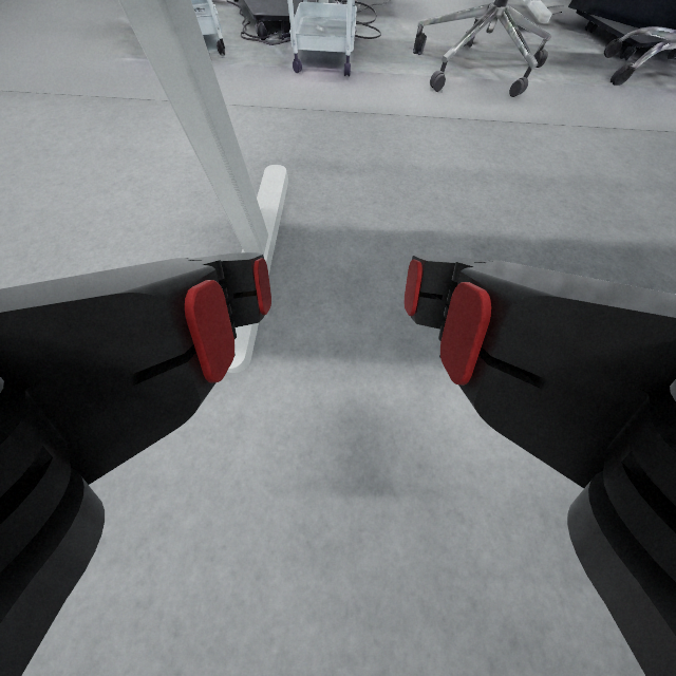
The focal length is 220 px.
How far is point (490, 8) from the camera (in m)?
0.899
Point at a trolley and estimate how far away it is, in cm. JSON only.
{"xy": [342, 32], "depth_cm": 103.1}
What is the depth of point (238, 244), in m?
0.617
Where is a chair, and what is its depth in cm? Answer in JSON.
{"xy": [488, 16], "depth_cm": 89.5}
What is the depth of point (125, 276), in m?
0.065
